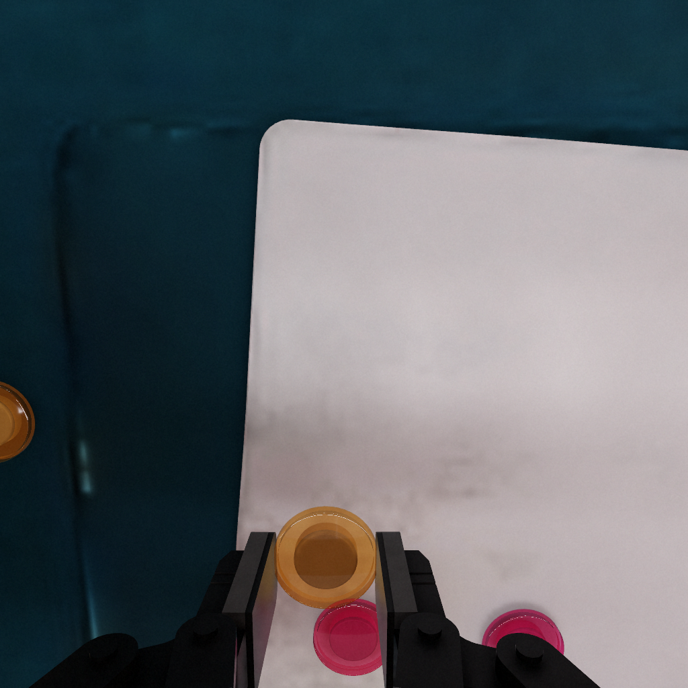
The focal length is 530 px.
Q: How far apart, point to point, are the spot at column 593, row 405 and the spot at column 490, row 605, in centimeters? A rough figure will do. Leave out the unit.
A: 8
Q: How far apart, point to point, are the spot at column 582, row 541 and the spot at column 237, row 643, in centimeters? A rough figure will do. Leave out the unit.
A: 14
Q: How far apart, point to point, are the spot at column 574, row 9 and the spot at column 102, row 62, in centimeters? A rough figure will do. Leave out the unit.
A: 15
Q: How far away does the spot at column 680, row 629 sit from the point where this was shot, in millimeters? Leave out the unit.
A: 201
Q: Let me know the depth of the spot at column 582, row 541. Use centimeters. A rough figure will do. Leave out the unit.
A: 19
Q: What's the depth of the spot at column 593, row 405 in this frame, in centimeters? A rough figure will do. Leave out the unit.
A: 19
